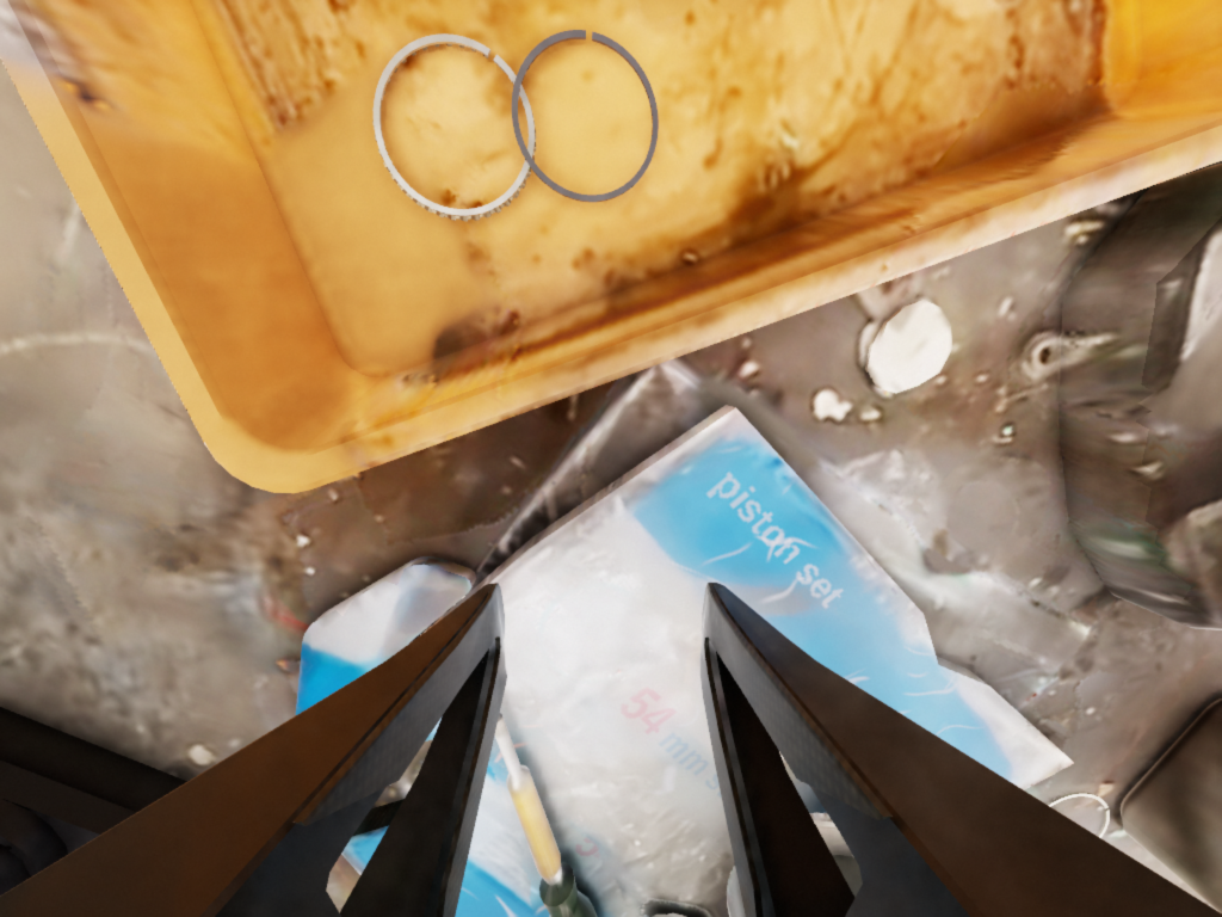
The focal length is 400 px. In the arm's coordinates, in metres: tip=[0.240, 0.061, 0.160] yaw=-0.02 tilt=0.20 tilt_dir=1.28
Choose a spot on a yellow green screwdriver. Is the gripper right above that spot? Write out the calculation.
Yellow green screwdriver: pixel (541, 843)
Spot straight below the gripper: (592, 505)
Offset right in the image: about -0.026 m
Offset up in the image: about -0.161 m
Image right, in the arm's axes = (cos(yaw), sin(yaw)) = (cos(-0.02), sin(-0.02)) = (1.000, -0.020)
Image up, in the arm's axes = (-sin(yaw), cos(yaw)) = (0.020, 1.000)
Move = offset right * image right + offset up * image up = -0.026 * (1.000, -0.020) + (-0.161) * (0.020, 1.000) = (-0.029, -0.160) m
Goal = tip + move = (0.240, 0.061) + (-0.029, -0.160) = (0.211, -0.099) m
Length of the move = sqrt((-0.029)^2 + (-0.160)^2) = 0.163 m
Lined up (within 0.02 m)? 0.163 >= 0.02, so no
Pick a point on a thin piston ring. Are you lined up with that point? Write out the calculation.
Thin piston ring: pixel (406, 53)
Spot straight below the gripper: (592, 505)
Offset right in the image: about -0.061 m
Offset up in the image: about 0.160 m
Image right, in the arm's axes = (cos(yaw), sin(yaw)) = (cos(-0.02), sin(-0.02)) = (1.000, -0.020)
Image up, in the arm's axes = (-sin(yaw), cos(yaw)) = (0.020, 1.000)
Move = offset right * image right + offset up * image up = -0.061 * (1.000, -0.020) + 0.160 * (0.020, 1.000) = (-0.058, 0.161) m
Goal = tip + move = (0.240, 0.061) + (-0.058, 0.161) = (0.182, 0.222) m
Length of the move = sqrt((-0.058)^2 + 0.161^2) = 0.171 m
Lined up (within 0.02 m)? 0.171 >= 0.02, so no
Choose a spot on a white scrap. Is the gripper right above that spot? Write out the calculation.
White scrap: pixel (923, 350)
Spot straight below the gripper: (592, 505)
Offset right in the image: about 0.140 m
Offset up in the image: about 0.064 m
Image right, in the arm's axes = (cos(yaw), sin(yaw)) = (cos(-0.02), sin(-0.02)) = (1.000, -0.020)
Image up, in the arm's axes = (-sin(yaw), cos(yaw)) = (0.020, 1.000)
Move = offset right * image right + offset up * image up = 0.140 * (1.000, -0.020) + 0.064 * (0.020, 1.000) = (0.141, 0.061) m
Goal = tip + move = (0.240, 0.061) + (0.141, 0.061) = (0.381, 0.122) m
Length of the move = sqrt(0.141^2 + 0.061^2) = 0.154 m
Lined up (within 0.02 m)? 0.154 >= 0.02, so no
